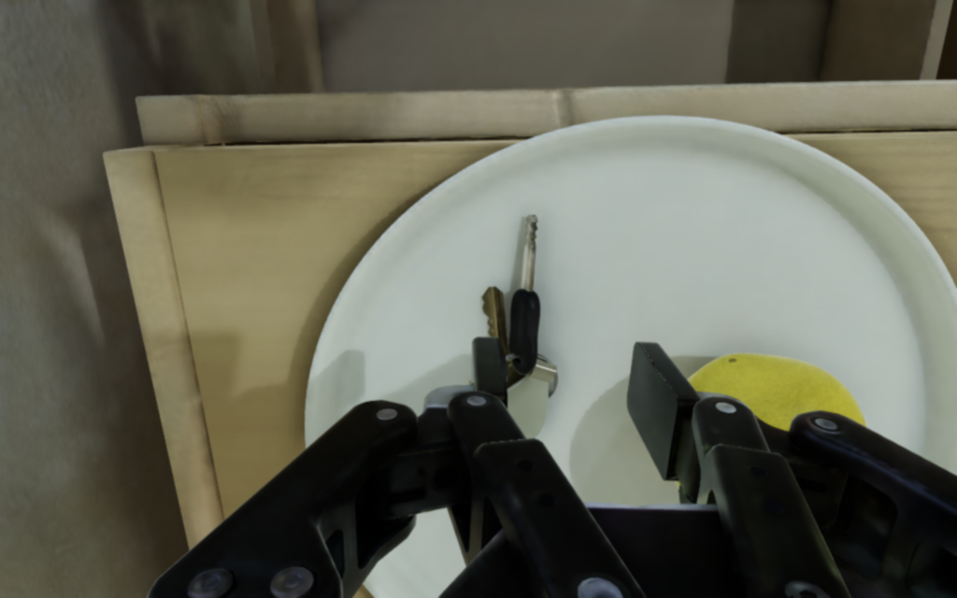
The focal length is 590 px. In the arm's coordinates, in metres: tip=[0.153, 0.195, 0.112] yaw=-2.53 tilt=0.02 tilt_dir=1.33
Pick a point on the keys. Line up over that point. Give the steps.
Keys: pixel (522, 344)
Spot straight below the gripper: (541, 296)
Error right in the picture ≈ -0.007 m
Error up in the picture ≈ -0.015 m
Picture right, in the arm's axes = (cos(yaw), sin(yaw)) = (cos(-2.53), sin(-2.53)) = (-0.819, -0.574)
Picture up, in the arm's axes = (-sin(yaw), cos(yaw)) = (0.574, -0.819)
Move = error right × picture right + error up × picture up = -0.007 × (-0.819, -0.574) + (-0.015) × (0.574, -0.819) = (-0.003, 0.016) m
Goal = tip + move = (0.153, 0.195) + (-0.003, 0.016) = (0.150, 0.211) m
Length of the move = √((-0.003)² + 0.016²) = 0.016 m
Lined up to begin with (within 0.02 m)? 0.016 < 0.02, so yes
